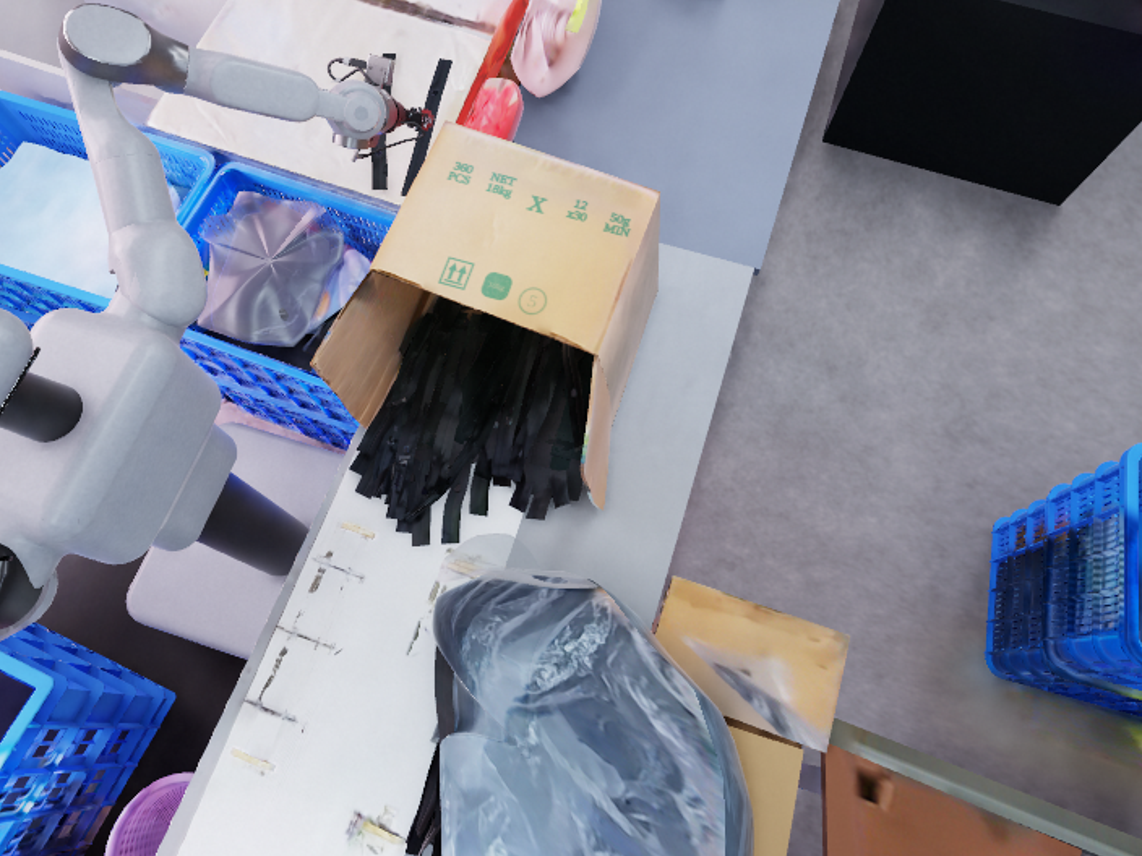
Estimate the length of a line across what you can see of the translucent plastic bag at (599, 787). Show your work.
Actual size ≈ 43.5 cm
Opposite edges: (439, 778), (749, 796)
Size in the image = √((749 − 439)² + (796 − 778)²) = 311 px
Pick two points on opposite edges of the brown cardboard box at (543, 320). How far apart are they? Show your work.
Actual size ≈ 45.6 cm
Opposite edges: (373, 262), (637, 353)
Size in the image = √((637 − 373)² + (353 − 262)²) = 279 px
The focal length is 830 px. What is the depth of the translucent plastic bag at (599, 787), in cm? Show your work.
Distance from the camera = focal length × actual size / size in the image = 830 × 43.5 / 311 = 116.1 cm
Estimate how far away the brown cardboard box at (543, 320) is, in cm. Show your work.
Distance from the camera = focal length × actual size / size in the image = 830 × 45.6 / 279 = 135.7 cm
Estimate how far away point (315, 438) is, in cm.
221.3
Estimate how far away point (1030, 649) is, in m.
1.800
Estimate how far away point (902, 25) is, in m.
2.169
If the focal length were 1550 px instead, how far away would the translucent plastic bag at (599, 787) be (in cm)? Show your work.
Distance from the camera = focal length × actual size / size in the image = 1550 × 43.5 / 311 = 216.8 cm
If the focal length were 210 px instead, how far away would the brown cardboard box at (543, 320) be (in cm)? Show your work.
Distance from the camera = focal length × actual size / size in the image = 210 × 45.6 / 279 = 34.3 cm
